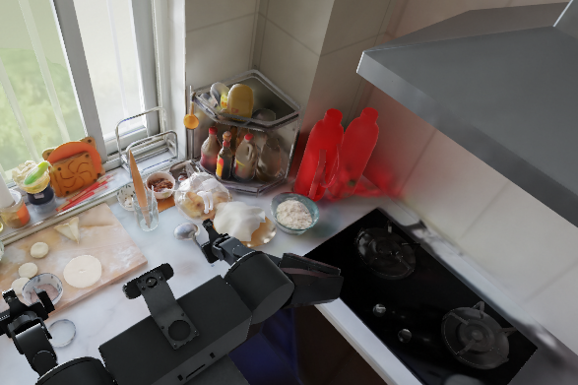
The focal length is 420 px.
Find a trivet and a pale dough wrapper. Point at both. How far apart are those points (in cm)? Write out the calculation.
Trivet: at (75, 173), depth ~ 155.0 cm
Pale dough wrapper: at (92, 270), depth ~ 142.1 cm
Gap across the image ~ 35.7 cm
Depth gap = 155.0 - 142.1 = 12.9 cm
Distance = sqrt(gap across the image**2 + depth gap**2) = sqrt(35.7**2 + 12.9**2) = 38.0 cm
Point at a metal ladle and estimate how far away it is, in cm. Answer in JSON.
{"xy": [188, 227], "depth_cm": 155.7}
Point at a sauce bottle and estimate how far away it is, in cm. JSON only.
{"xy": [212, 150], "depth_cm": 166.6}
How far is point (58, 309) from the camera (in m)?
1.336
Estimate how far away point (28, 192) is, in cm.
143.1
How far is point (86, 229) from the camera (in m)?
1.522
